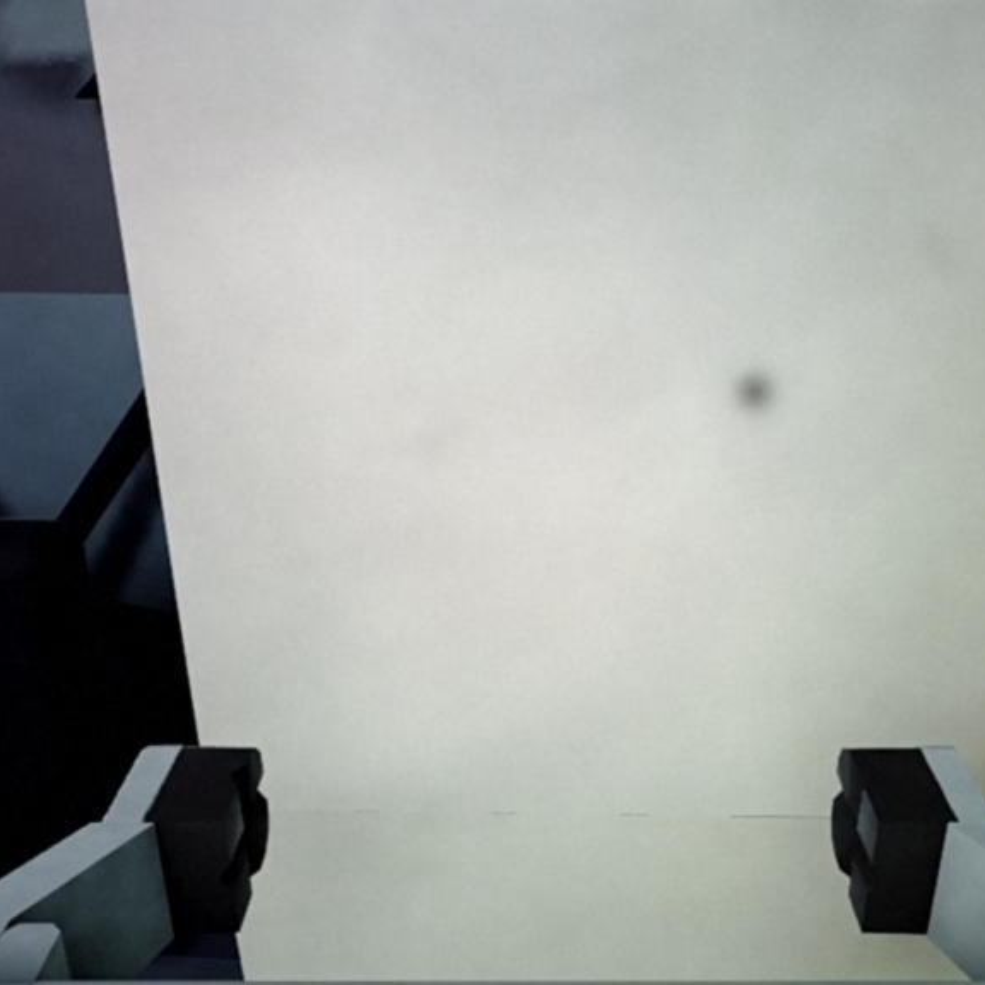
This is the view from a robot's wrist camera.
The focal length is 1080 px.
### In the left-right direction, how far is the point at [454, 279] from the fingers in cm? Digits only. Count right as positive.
-3.9

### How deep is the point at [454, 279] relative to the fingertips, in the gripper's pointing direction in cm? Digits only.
33.1

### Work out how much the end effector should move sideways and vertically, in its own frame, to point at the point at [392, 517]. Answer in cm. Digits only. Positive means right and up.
[-7.0, -11.2]

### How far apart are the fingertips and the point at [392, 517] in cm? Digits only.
35.5

